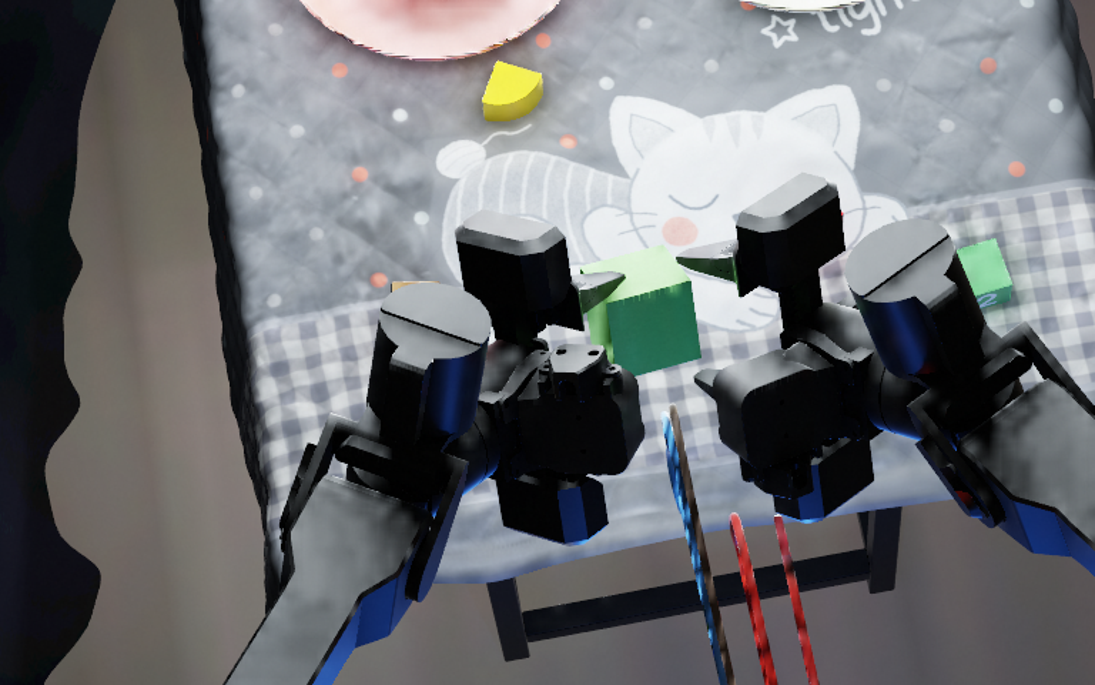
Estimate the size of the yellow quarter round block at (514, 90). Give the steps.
Real span ≈ 3.5 cm
Edges: (505, 120), (521, 68)
Apparent span = sqrt((521 - 505)^2 + (120 - 68)^2) = 54 px
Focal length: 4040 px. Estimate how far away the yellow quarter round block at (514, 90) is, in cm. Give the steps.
Depth = focal length * real span / apparent span = 4040 * 3.5 / 54 = 261.9 cm
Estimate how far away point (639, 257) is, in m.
2.23
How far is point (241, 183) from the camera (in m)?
2.44
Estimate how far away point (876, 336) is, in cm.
204.3
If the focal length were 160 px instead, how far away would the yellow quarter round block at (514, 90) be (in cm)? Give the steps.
Depth = focal length * real span / apparent span = 160 * 3.5 / 54 = 10.4 cm
